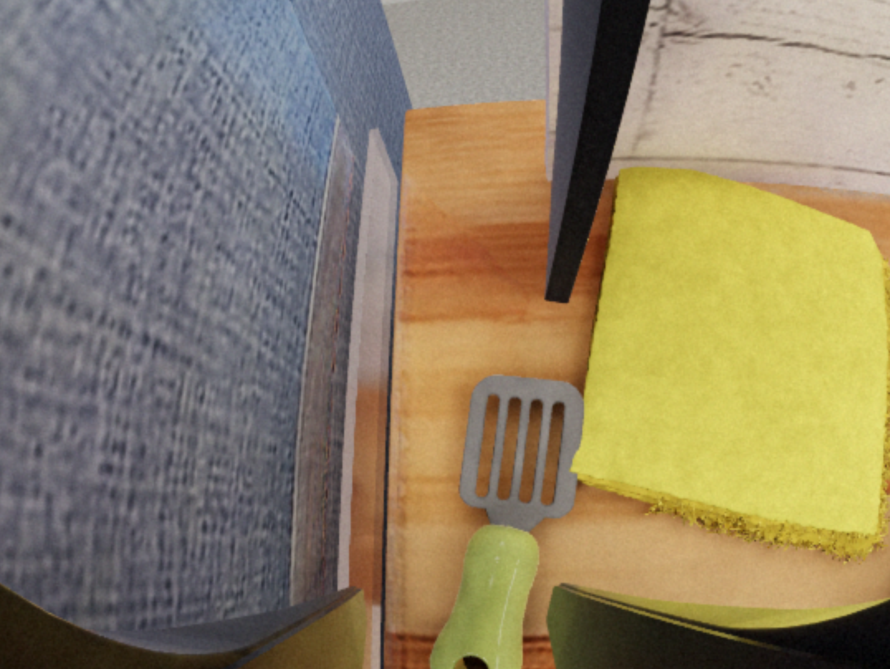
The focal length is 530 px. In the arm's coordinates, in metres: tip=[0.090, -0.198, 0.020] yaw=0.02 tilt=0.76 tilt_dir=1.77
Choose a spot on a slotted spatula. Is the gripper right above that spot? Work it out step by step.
Slotted spatula: pixel (485, 603)
Where the gripper would land: (469, 591)
Offset right in the picture: about 0.004 m
Offset up in the picture: about -0.002 m
Picture right, in the arm's axes = (cos(yaw), sin(yaw)) = (cos(0.02), sin(0.02)) = (1.000, 0.020)
Picture up, in the arm's axes = (-sin(yaw), cos(yaw)) = (-0.020, 1.000)
Move = offset right * picture right + offset up * picture up = 0.004 * (1.000, 0.020) + (-0.002) * (-0.020, 1.000) = (0.004, -0.002) m
New position = tip + move = (0.090, -0.198) + (0.004, -0.002) = (0.094, -0.200) m
Distance to move = sqrt(0.004^2 + (-0.002)^2) = 0.004 m
Lined up (within 0.02 m)? 0.004 < 0.02, so yes
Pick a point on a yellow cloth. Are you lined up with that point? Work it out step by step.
Yellow cloth: pixel (707, 274)
Where the gripper would land: (469, 591)
Offset right in the picture: about 0.075 m
Offset up in the picture: about 0.087 m
Picture right, in the arm's axes = (cos(yaw), sin(yaw)) = (cos(0.02), sin(0.02)) = (1.000, 0.020)
Picture up, in the arm's axes = (-sin(yaw), cos(yaw)) = (-0.020, 1.000)
Move = offset right * picture right + offset up * picture up = 0.075 * (1.000, 0.020) + 0.087 * (-0.020, 1.000) = (0.073, 0.088) m
New position = tip + move = (0.090, -0.198) + (0.073, 0.088) = (0.163, -0.110) m
Distance to move = sqrt(0.073^2 + 0.088^2) = 0.114 m
Lined up (within 0.02 m)? 0.114 >= 0.02, so no
